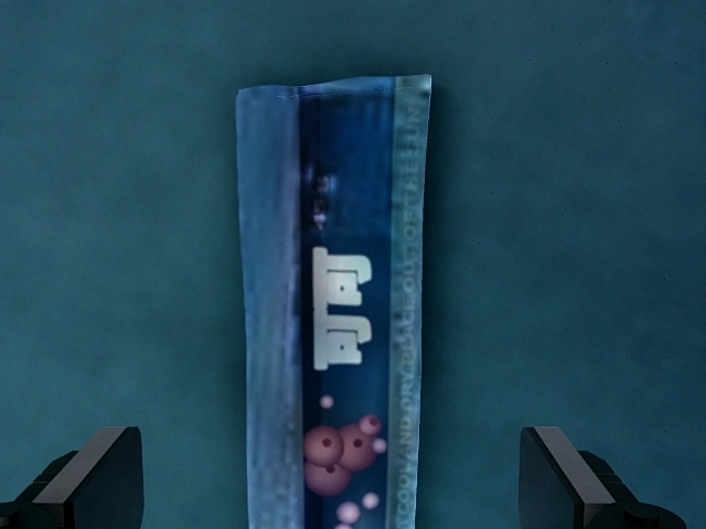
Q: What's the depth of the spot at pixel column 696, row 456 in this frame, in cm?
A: 23.9 centimetres
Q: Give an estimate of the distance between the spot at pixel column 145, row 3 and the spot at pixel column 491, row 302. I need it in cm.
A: 13.3 centimetres
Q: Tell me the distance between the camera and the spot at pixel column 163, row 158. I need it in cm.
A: 22.5 centimetres
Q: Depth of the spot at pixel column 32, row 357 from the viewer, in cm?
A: 23.6 centimetres
